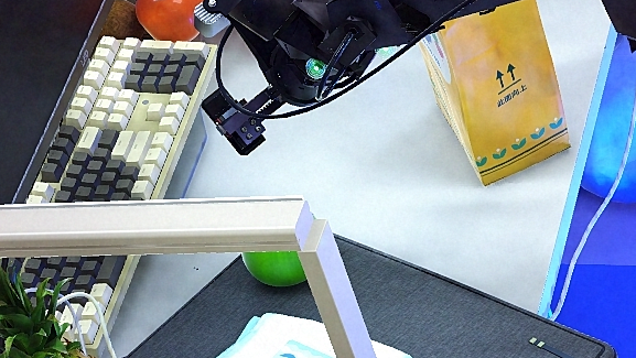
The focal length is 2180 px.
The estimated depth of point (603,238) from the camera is 2.60 m.
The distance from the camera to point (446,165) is 2.16 m.
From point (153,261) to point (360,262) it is 0.24 m.
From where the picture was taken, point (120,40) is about 2.38 m away.
